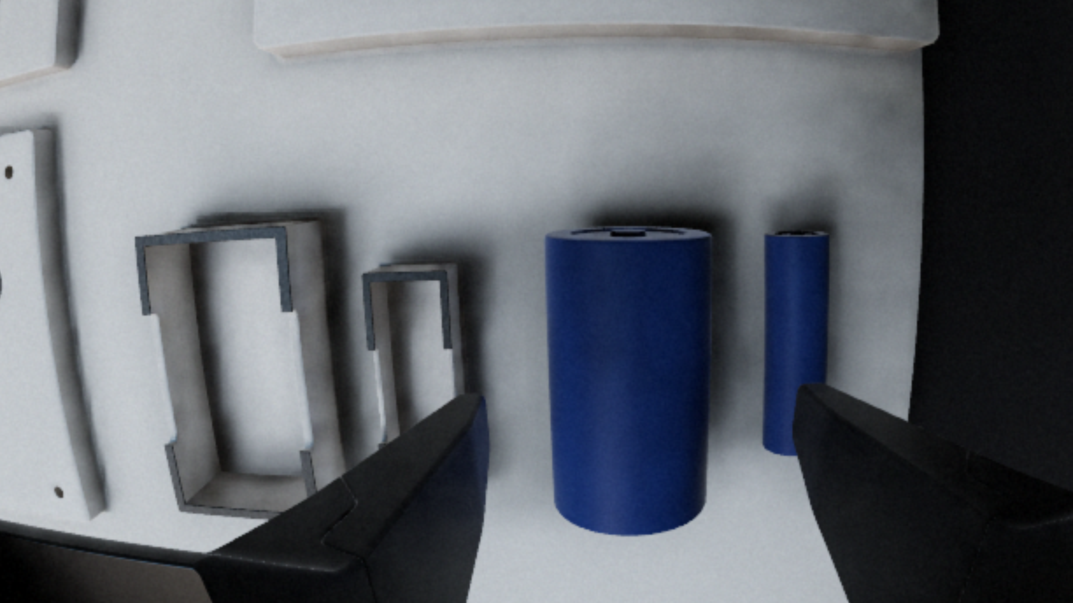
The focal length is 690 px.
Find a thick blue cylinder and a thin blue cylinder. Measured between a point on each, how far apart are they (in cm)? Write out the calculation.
Thick blue cylinder: pixel (651, 370), depth ~ 12.3 cm
Thin blue cylinder: pixel (788, 286), depth ~ 14.1 cm
Gap across the image ~ 3.4 cm
Depth gap = 14.1 - 12.3 = 1.8 cm
Straight-line distance = sqrt(gap across the image**2 + depth gap**2) = sqrt(3.4**2 + 1.8**2) = 3.8 cm
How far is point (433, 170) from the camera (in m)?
0.146
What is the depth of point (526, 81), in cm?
14.4
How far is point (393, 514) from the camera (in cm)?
6.6
